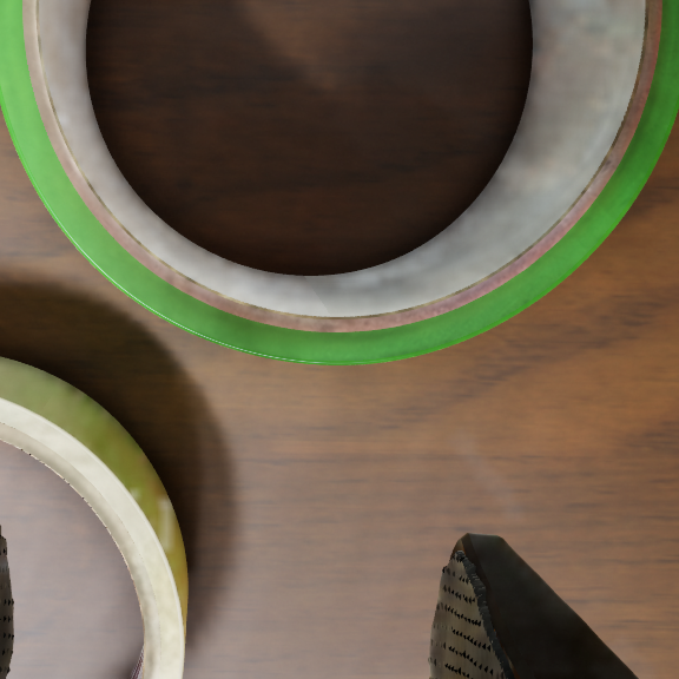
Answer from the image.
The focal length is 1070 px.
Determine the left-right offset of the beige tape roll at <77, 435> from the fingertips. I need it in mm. Left 27 millimeters
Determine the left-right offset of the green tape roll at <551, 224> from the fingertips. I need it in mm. Right 40 millimeters
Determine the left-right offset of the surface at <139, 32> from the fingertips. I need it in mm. Left 20 millimeters
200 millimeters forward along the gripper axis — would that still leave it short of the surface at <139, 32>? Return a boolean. False
